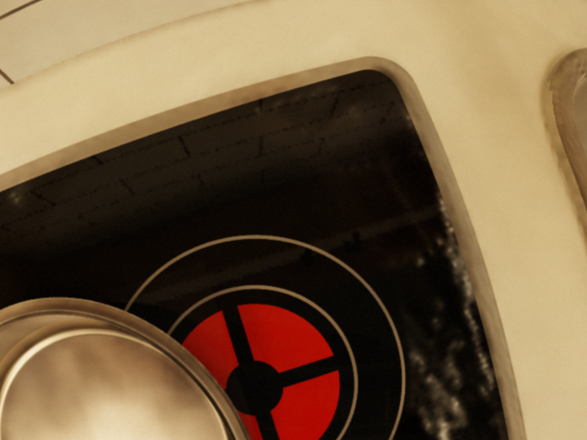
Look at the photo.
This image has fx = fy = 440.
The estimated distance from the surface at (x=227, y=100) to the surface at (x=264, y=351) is 7.9 centimetres.
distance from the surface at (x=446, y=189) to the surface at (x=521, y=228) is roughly 3.3 centimetres
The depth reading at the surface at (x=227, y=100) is 13.7 centimetres.
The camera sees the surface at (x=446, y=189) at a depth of 13.6 centimetres.
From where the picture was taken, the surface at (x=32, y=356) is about 11.5 centimetres away.
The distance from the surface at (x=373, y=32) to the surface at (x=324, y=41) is 1.9 centimetres.
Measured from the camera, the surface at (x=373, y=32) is 15.1 centimetres away.
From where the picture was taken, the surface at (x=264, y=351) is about 12.2 centimetres away.
